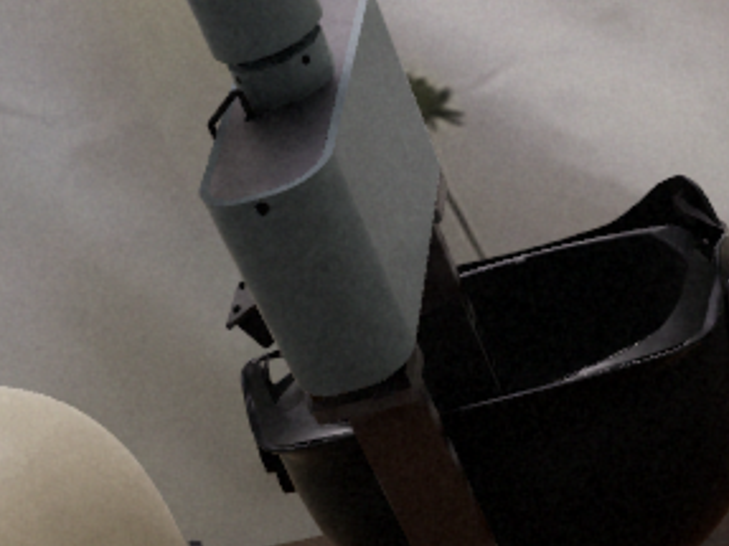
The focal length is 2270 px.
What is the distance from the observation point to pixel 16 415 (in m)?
0.997

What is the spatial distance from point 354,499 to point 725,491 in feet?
0.506

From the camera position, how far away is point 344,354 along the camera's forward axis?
0.767 meters

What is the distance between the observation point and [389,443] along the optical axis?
820mm

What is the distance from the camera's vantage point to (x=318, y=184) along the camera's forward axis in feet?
2.420

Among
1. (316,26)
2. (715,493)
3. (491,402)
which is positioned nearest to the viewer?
(316,26)

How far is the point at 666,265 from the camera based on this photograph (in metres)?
1.023

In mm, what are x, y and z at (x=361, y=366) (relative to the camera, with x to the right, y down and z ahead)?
(-1, 32, 770)

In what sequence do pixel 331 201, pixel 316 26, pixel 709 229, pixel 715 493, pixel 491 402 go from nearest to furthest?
1. pixel 331 201
2. pixel 316 26
3. pixel 491 402
4. pixel 715 493
5. pixel 709 229

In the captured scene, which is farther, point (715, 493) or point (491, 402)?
point (715, 493)

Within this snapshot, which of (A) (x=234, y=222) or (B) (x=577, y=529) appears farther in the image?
(B) (x=577, y=529)

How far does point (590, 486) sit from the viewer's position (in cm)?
87.8

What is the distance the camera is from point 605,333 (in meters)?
1.068

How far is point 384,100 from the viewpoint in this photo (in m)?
0.825

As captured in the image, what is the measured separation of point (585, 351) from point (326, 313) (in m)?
0.338

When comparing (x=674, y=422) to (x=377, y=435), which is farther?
(x=674, y=422)

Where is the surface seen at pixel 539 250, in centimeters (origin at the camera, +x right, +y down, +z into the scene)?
(8.4, -1.1, 109.0)

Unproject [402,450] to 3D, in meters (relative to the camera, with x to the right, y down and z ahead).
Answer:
(0.014, 0.064, 0.821)

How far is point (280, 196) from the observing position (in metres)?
0.734

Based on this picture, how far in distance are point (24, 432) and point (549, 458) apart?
0.247 meters

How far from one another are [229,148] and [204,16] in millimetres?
46

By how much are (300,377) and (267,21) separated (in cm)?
12.2

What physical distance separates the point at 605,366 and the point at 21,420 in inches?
10.61
